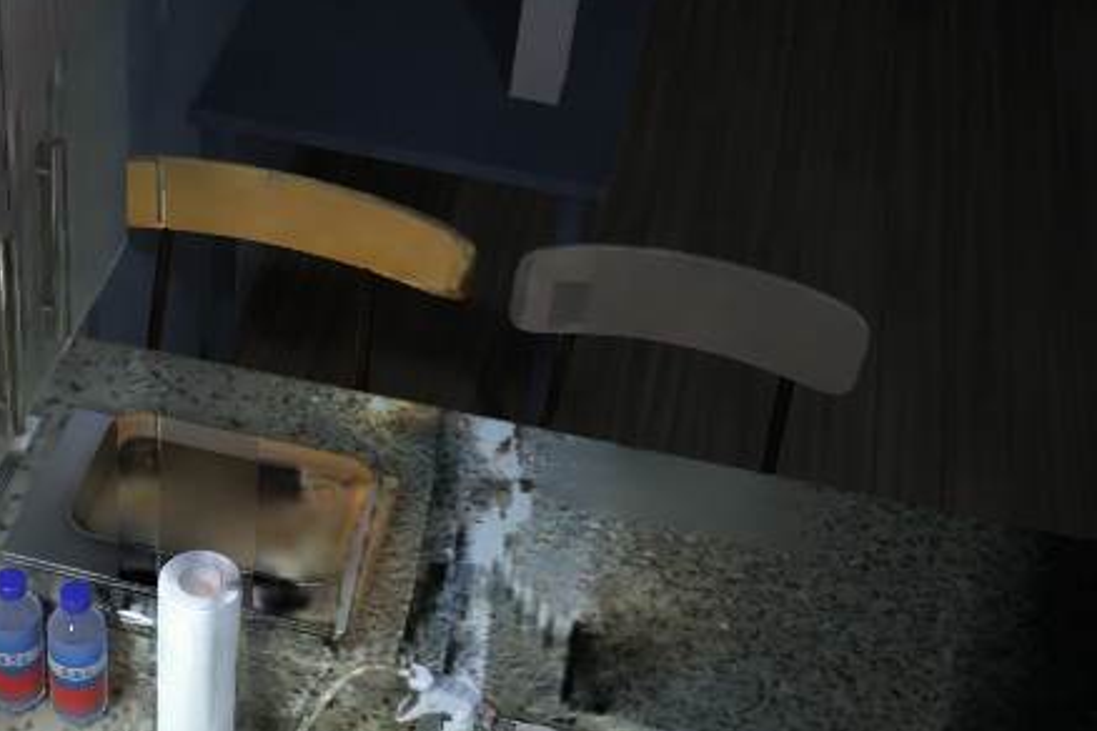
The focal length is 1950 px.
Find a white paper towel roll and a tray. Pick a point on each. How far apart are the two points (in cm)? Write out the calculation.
White paper towel roll: at (186, 644), depth ≈ 180.6 cm
Tray: at (234, 474), depth ≈ 210.7 cm
Gap in the image plane ≈ 14.2 cm
Depth gap = 210.7 − 180.6 = 30.1 cm
Distance = √(gap in the image plane² + depth gap²) = √(14.2² + 30.1²) = 33.3 cm
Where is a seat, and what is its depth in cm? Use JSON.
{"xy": [752, 334], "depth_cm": 235.9}
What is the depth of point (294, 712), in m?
2.023
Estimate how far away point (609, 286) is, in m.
2.366
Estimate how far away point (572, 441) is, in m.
2.205
